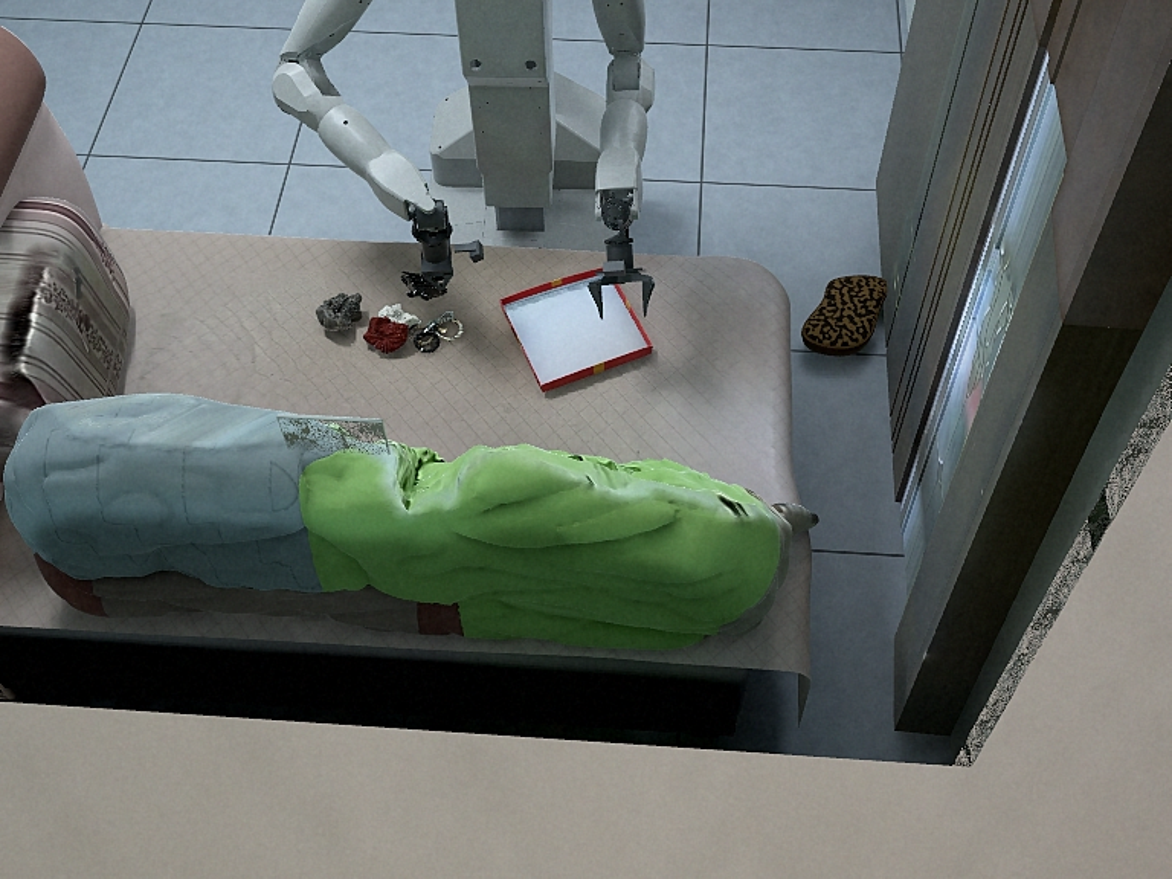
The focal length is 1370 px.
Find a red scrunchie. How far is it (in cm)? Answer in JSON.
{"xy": [391, 336], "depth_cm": 307.8}
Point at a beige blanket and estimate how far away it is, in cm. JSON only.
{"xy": [788, 516], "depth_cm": 273.2}
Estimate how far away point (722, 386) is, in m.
3.017
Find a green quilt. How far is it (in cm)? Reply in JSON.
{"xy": [502, 507], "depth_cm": 229.6}
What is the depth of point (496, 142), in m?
3.242
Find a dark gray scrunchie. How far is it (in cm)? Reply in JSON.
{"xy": [330, 318], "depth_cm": 309.5}
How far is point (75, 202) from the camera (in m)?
3.159
